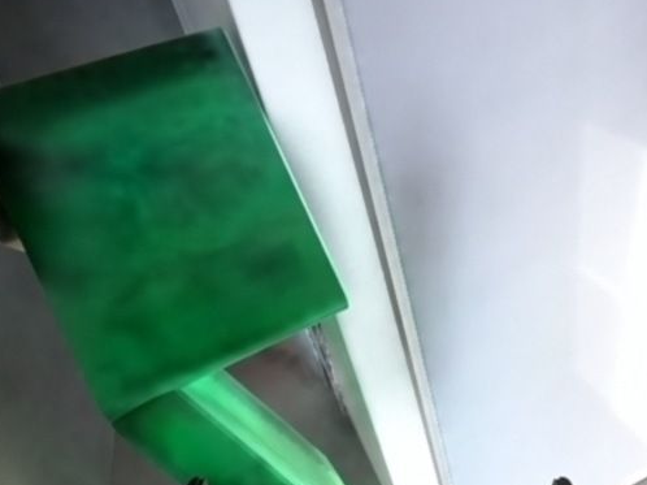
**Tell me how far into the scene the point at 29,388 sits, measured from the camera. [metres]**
~0.327 m

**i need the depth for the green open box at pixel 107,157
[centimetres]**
~13.1 cm

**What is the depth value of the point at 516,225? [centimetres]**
~17.0 cm

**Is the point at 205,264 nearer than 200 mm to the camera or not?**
yes

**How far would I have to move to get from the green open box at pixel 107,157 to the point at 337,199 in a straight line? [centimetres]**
~6.0 cm

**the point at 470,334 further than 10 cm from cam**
yes

